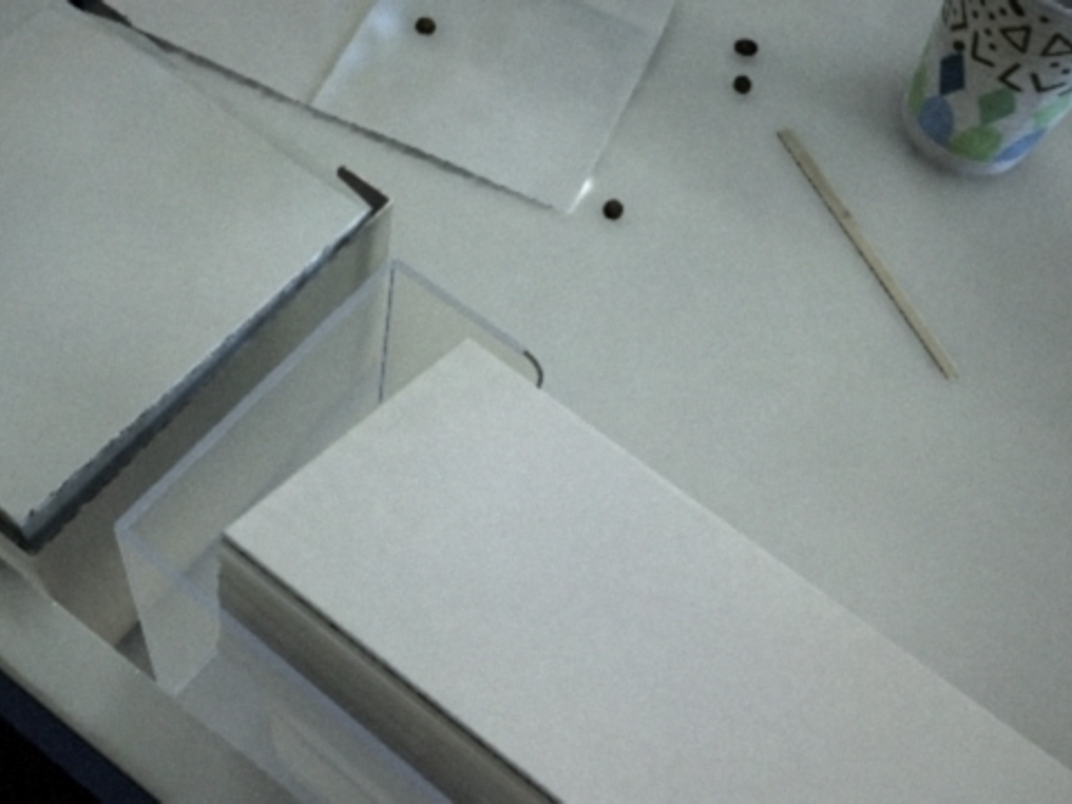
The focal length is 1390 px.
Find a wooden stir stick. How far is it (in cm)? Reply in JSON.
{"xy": [852, 226], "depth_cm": 59.7}
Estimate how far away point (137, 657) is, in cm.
48.1
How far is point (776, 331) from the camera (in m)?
0.570
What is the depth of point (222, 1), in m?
0.622
